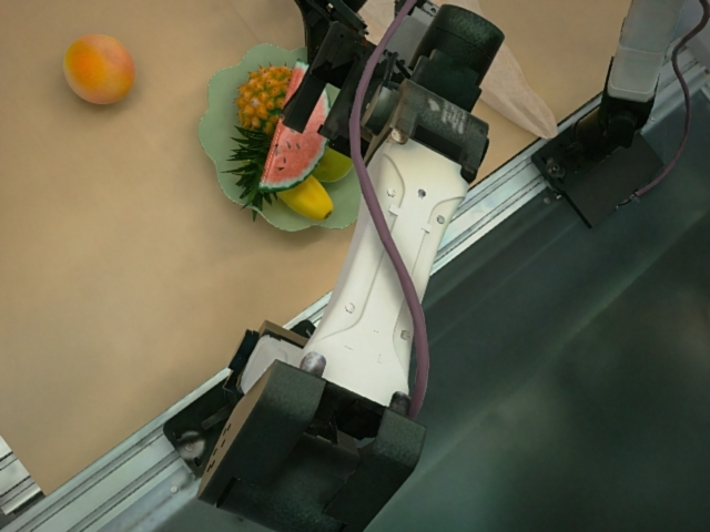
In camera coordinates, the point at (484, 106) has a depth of 101 centimetres.
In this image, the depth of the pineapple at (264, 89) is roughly 80 centimetres.
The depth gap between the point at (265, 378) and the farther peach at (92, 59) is 40 centimetres.
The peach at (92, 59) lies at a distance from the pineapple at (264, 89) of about 19 centimetres.
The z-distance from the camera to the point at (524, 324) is 93 centimetres.
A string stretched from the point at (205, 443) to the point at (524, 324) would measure 43 centimetres.
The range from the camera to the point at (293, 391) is 36 centimetres.
